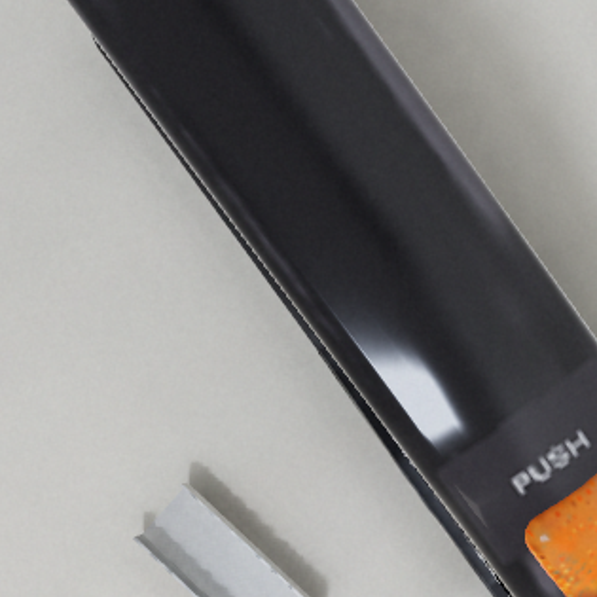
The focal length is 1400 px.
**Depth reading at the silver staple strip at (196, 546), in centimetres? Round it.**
approx. 24 cm

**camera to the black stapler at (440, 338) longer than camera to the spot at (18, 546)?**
nope

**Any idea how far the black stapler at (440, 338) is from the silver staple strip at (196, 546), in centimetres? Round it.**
approx. 8 cm

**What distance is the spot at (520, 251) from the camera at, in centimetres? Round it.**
approx. 18 cm

